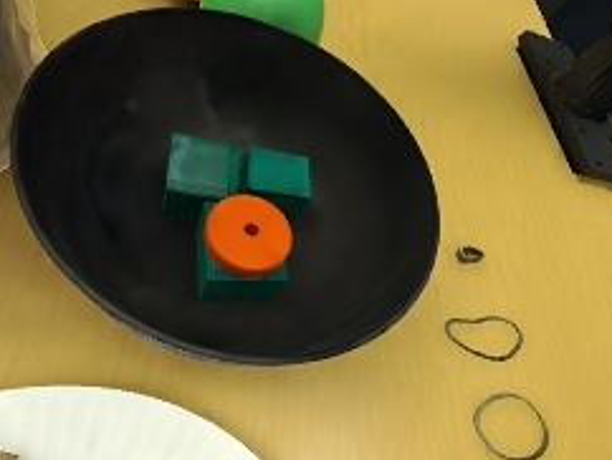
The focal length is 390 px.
Could you tell me whether the orange ring block near (244, 226) would fit into a gap 3 inches wide? Write 1 for yes and 0 for no. Answer: 1
At what distance from the camera does the orange ring block near (244, 226) appear? Answer: around 6.7 inches
